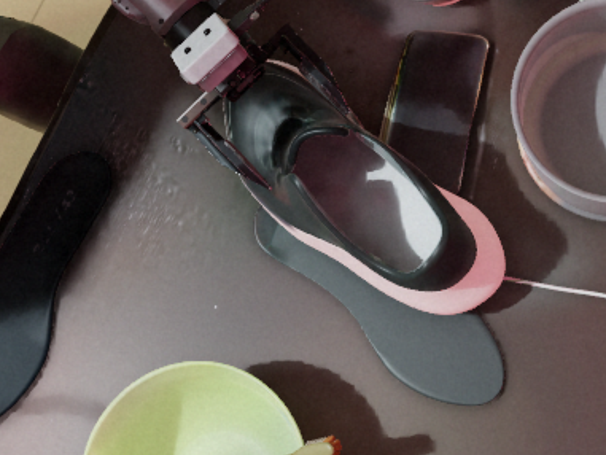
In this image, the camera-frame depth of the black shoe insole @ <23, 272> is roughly 1.27m.
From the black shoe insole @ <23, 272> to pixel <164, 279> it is 0.13m.
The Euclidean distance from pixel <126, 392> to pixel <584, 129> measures 0.45m.
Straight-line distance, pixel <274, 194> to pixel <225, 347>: 0.15m.
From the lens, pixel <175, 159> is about 1.26m away.
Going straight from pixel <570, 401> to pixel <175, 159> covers 0.41m.
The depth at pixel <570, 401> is 1.16m.
